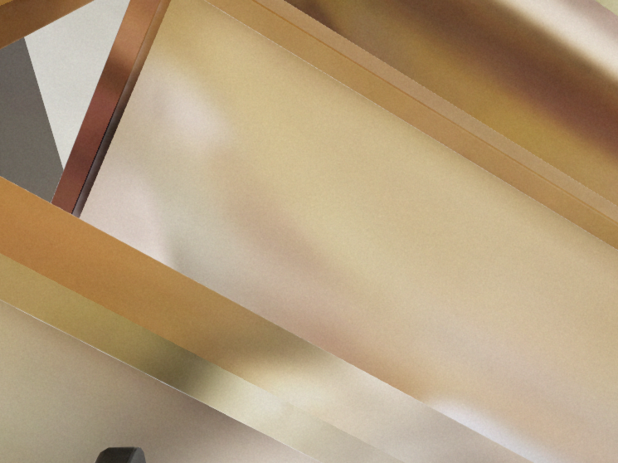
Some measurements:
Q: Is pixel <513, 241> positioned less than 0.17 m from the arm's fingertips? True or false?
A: False
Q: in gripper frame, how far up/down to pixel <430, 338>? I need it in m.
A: Down 0.124 m
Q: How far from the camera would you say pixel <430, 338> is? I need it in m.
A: 0.430 m
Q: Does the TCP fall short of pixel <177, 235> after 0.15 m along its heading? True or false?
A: True
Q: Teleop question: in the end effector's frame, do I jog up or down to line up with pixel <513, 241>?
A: Down
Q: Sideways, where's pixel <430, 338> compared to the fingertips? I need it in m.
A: Right 0.008 m
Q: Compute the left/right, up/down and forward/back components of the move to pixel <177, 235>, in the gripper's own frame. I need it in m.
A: Left 0.118 m, down 0.071 m, forward 0.260 m
